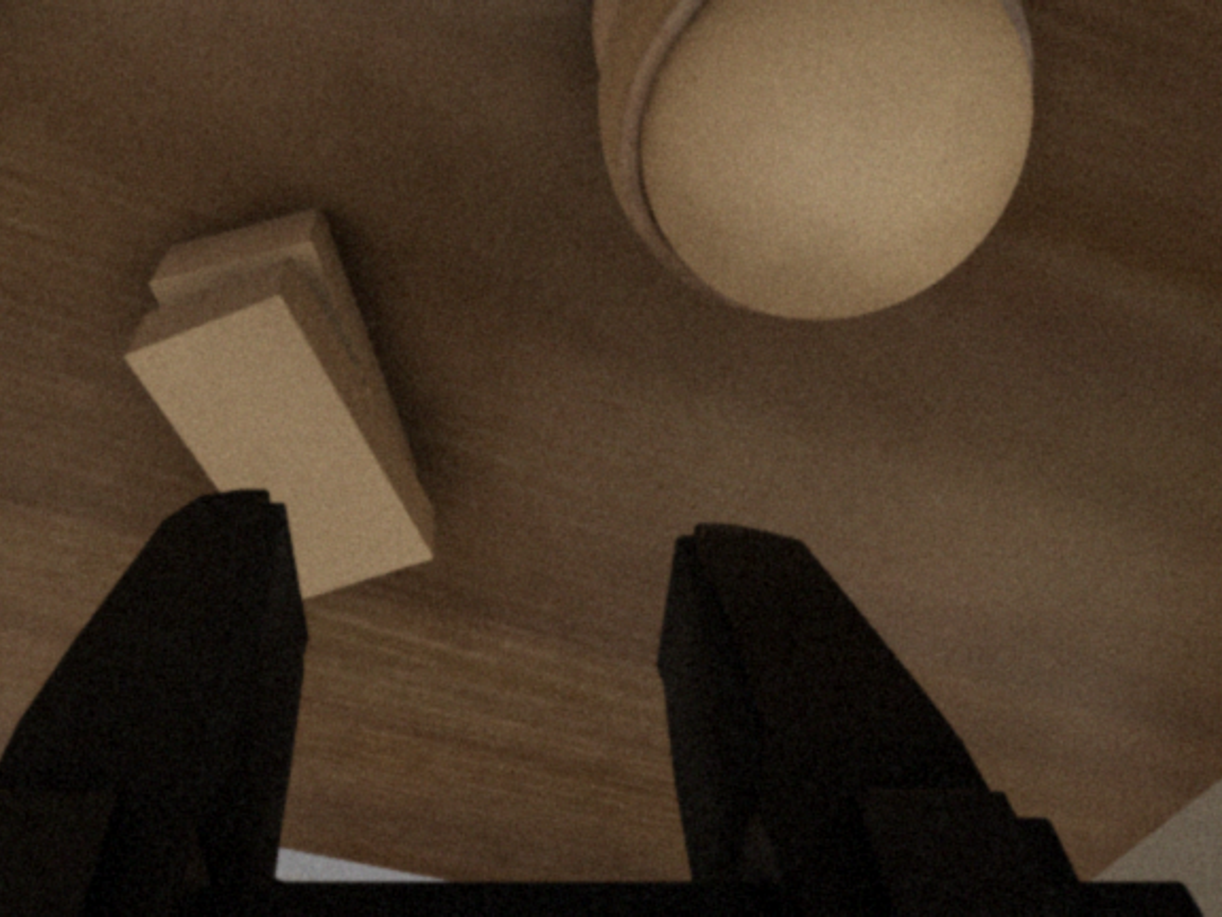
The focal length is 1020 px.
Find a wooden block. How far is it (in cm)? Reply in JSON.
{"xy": [208, 351], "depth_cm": 16.6}
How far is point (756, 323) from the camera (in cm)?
19.7
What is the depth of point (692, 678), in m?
0.091
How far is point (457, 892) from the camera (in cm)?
7.2
